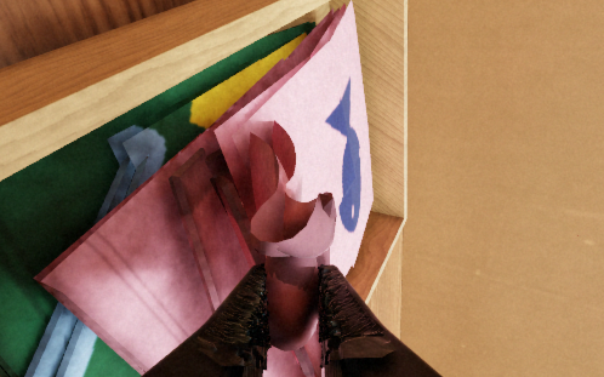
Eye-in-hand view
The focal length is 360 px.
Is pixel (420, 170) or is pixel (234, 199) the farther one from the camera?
Pixel (420, 170).
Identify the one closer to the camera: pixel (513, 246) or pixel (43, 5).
Pixel (43, 5) is in front.
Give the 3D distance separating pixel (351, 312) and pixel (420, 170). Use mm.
My estimate is 492 mm.
